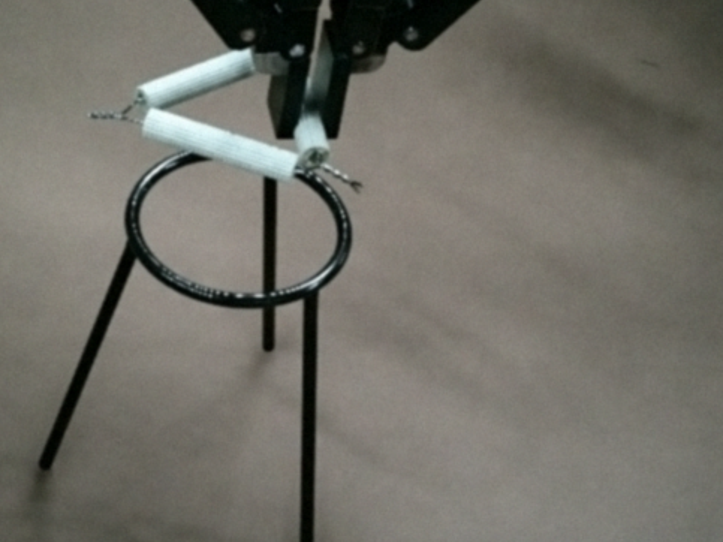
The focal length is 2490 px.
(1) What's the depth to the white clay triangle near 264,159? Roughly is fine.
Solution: 0.85 m
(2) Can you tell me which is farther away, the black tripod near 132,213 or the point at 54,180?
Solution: the point at 54,180
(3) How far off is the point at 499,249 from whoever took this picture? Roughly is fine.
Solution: 1.09 m
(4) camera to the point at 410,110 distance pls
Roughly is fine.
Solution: 1.15 m
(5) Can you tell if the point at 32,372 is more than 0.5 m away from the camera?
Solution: yes
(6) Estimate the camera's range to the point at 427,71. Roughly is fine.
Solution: 1.17 m
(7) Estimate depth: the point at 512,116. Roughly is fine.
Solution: 1.16 m
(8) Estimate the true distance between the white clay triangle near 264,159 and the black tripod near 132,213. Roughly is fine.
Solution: 0.06 m
